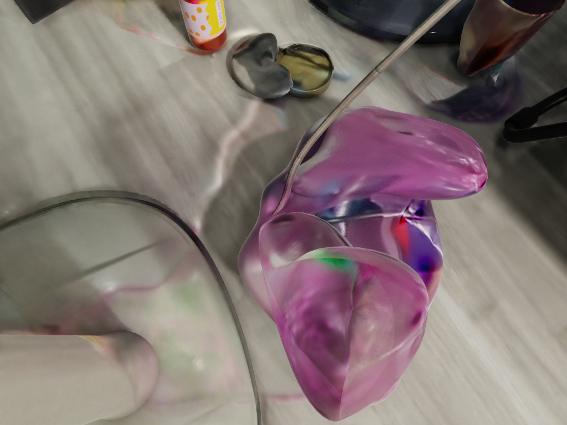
Q1. depth from camera for the pink plastic bag at (370,214)
[millimetres] Format: JSON
A1. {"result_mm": 335}

Q2. checking depth order, the beige cable at (289,182) or point (268,82) nearer the camera? Format: JSON
A2. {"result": "beige cable at (289,182)"}

Q3. What's the camera-distance offset of point (91,236) beyond point (385,181) (millimetres)? Format: JSON
A3. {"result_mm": 60}

Q4. How far back from the lens is point (302,190) (millimetres)? Format: JSON
A4. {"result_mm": 344}

Q5. What is the distance between the camera and point (162,252) (millimetres)? Format: JSON
A5. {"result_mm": 386}

Q6. Give me the direct distance from the pink plastic bag at (370,214) to point (302,190). [millimetres] Format: JSON
A6. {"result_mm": 61}

Q7. How much distance lies between the beige cable at (289,182) and point (213,314), point to point (millimetres)? Format: JSON
A7. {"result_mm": 143}

Q8. Tell me the distance from the camera to point (213,314). [millimetres] Format: JSON
A8. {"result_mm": 376}

